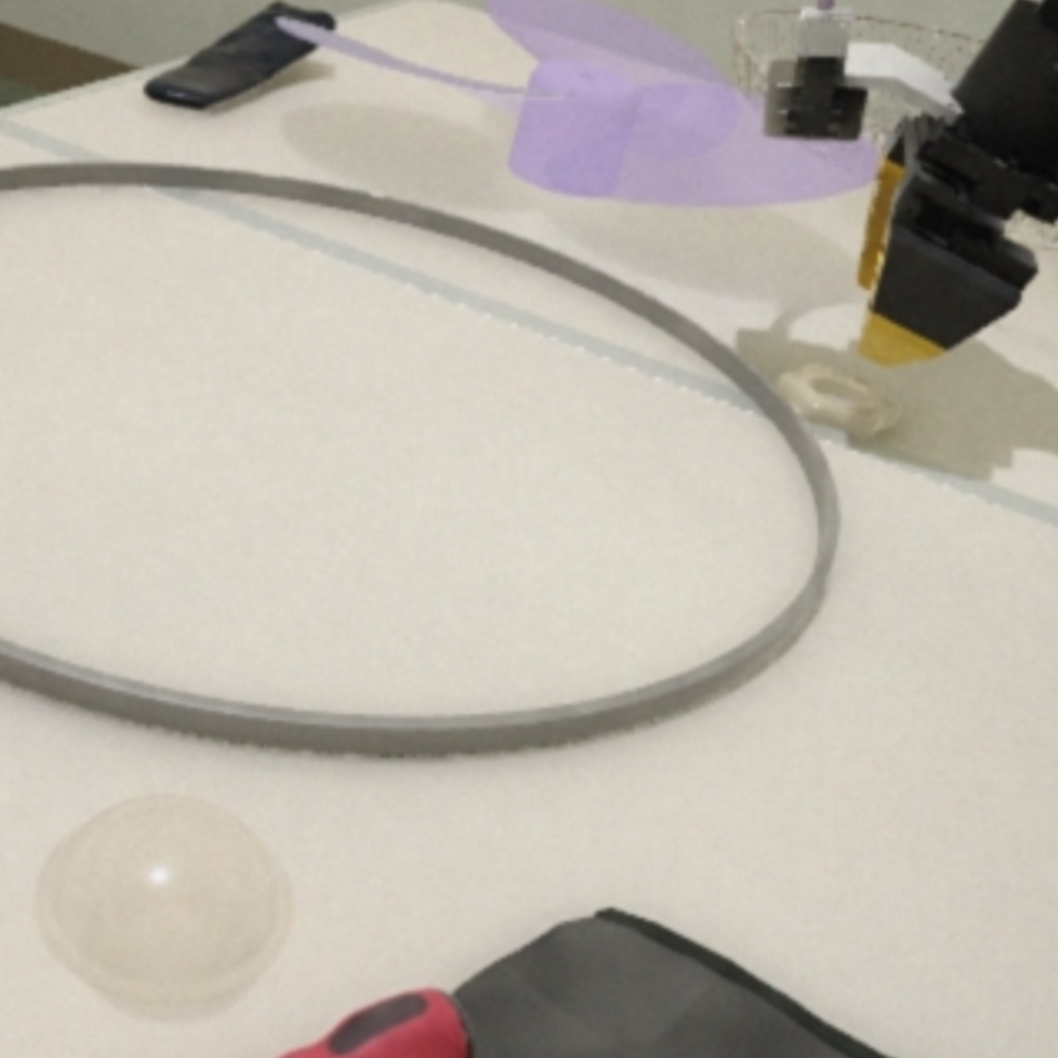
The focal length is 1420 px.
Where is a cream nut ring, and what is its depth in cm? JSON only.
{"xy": [846, 385], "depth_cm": 68.1}
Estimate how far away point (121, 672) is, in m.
0.41
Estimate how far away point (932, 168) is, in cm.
58.0
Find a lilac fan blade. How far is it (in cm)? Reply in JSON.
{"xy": [635, 118], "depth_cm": 84.8}
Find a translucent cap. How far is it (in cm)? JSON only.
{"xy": [178, 916], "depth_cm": 30.5}
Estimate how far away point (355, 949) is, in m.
0.35
